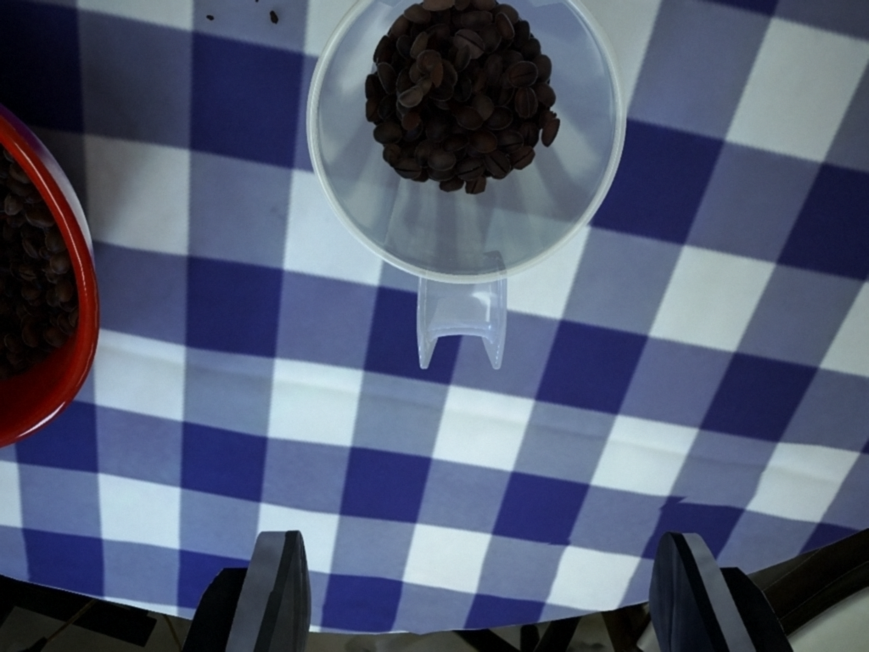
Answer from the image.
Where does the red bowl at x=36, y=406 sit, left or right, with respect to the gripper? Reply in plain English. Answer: Left, that's it.
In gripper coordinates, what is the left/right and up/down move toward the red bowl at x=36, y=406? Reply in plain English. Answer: Move the gripper 16.0 centimetres to the left and 5.5 centimetres down.
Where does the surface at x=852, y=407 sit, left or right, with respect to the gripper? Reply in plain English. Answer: Right, that's it.
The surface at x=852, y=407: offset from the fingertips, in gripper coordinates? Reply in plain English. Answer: The TCP reaches the surface at x=852, y=407 after a tool-frame translation of 18.8 centimetres to the right, 9.1 centimetres down and 16.8 centimetres forward.
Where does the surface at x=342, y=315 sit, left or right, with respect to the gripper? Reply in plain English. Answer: Left, that's it.
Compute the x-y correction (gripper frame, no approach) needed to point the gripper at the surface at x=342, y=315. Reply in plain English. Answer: Aligning the claw with the surface at x=342, y=315 in the gripper's frame takes 4.9 centimetres to the left and 4.4 centimetres down.
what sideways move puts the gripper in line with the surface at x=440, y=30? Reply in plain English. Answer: Something like 0.6 centimetres to the left.
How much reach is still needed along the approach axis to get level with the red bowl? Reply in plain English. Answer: 11.9 centimetres ahead.
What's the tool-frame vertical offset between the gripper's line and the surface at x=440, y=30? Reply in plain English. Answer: Moving 7.3 centimetres up aligns it.
